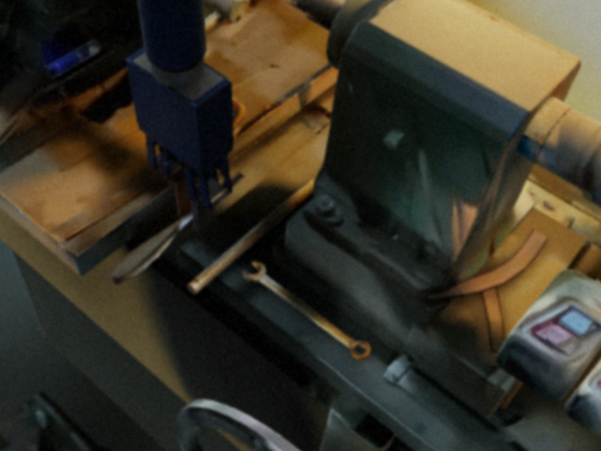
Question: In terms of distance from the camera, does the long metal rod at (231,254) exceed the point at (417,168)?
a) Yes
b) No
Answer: a)

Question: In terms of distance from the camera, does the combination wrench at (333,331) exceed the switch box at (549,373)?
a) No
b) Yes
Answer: b)

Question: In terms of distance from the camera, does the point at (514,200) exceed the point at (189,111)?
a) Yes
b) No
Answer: a)

